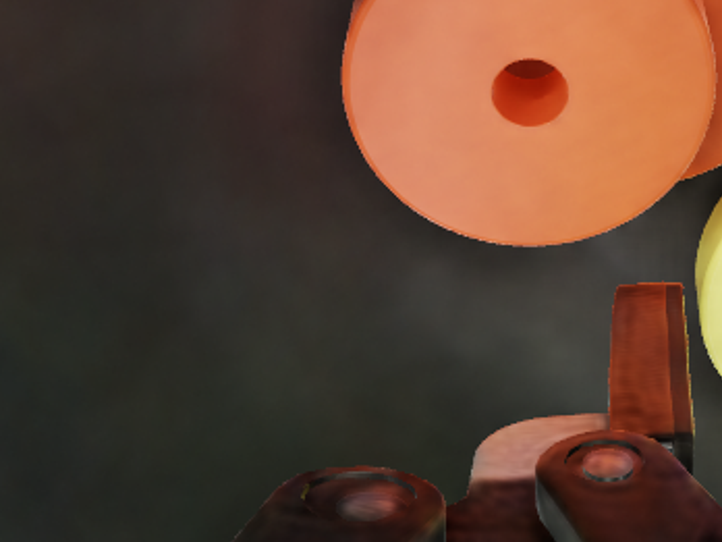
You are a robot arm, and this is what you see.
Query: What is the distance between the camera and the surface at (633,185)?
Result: about 154 mm
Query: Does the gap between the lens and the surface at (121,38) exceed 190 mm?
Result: no
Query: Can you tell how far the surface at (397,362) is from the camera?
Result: about 180 mm
